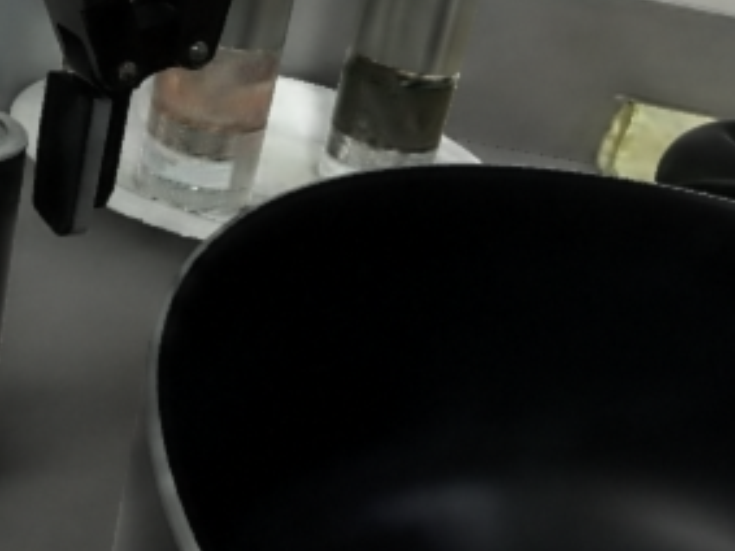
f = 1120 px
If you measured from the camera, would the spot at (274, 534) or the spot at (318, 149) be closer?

spot at (274, 534)

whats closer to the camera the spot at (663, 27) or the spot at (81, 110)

spot at (81, 110)

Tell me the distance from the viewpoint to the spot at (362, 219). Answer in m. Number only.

0.254

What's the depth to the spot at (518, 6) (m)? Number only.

0.615

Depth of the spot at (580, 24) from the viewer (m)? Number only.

0.626

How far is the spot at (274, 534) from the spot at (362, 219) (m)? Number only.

0.080

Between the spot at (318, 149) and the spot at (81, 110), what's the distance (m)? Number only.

0.316

